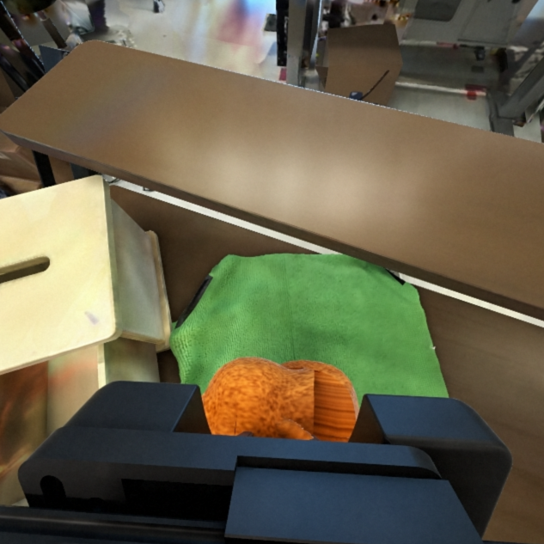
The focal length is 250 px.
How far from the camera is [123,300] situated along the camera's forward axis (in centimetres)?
21.3

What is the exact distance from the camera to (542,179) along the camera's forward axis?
0.19 m

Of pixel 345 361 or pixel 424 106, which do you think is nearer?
pixel 345 361

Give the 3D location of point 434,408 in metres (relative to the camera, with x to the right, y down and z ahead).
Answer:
(0.029, 0.024, 0.045)

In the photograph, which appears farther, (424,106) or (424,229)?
(424,106)

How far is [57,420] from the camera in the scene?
0.24 meters

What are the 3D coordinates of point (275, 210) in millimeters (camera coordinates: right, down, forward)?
(3, -46, 188)

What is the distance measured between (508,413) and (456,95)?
1810 mm

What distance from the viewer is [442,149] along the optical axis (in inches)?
8.07

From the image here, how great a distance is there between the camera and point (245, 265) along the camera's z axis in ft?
1.01

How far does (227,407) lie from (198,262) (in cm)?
21.4

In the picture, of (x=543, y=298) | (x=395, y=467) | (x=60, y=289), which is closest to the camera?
(x=395, y=467)

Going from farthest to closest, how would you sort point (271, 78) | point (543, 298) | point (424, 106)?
point (271, 78) → point (424, 106) → point (543, 298)

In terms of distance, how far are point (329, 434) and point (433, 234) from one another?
147 millimetres

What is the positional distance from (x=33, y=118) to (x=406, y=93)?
178.7cm

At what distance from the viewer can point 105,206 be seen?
0.706 ft

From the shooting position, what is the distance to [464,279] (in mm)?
164

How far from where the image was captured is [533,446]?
237 millimetres

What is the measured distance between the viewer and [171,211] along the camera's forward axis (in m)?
0.34

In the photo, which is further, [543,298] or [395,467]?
[543,298]

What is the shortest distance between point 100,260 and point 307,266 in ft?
0.68

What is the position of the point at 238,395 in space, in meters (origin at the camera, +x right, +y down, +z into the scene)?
(-0.017, 0.063, 0.130)

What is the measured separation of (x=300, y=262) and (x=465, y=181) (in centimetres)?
17.1
